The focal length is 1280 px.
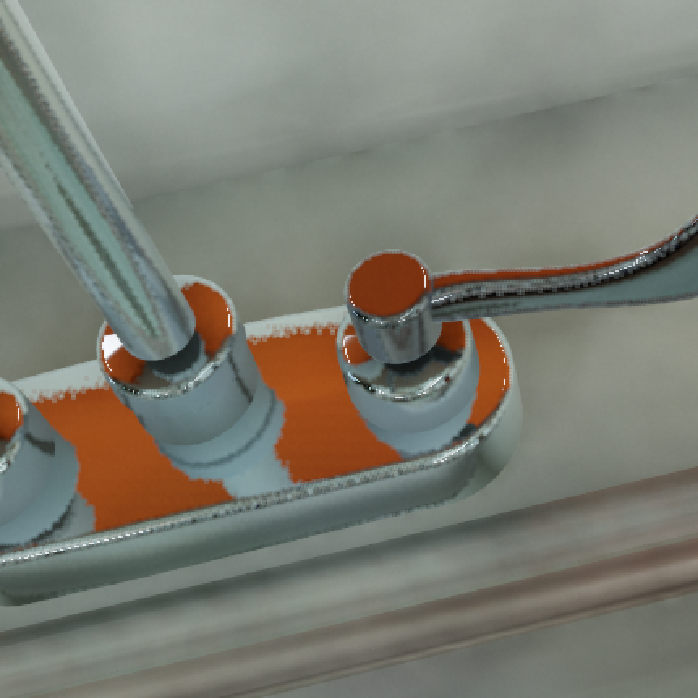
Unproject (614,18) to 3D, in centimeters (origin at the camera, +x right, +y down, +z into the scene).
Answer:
(7.3, -9.1, 34.8)

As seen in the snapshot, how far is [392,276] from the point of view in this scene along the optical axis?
0.271 metres

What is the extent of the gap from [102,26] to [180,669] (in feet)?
0.518

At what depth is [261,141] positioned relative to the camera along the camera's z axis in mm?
370

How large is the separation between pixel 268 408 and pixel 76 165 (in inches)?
3.73

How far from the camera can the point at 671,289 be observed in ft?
0.866

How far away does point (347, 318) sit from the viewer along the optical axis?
0.298 m

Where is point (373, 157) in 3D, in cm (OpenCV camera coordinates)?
(0.8, -5.6, 37.7)

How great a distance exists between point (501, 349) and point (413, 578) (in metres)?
0.059

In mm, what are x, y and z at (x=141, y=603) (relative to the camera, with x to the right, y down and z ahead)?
(-50, 62, 317)

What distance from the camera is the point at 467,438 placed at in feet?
0.971

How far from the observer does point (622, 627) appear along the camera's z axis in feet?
1.023

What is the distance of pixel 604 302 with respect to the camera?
0.879ft

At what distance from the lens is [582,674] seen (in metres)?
0.337

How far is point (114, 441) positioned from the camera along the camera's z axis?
1.022 ft

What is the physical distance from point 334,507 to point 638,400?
0.083 metres

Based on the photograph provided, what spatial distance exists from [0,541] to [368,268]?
0.109 meters
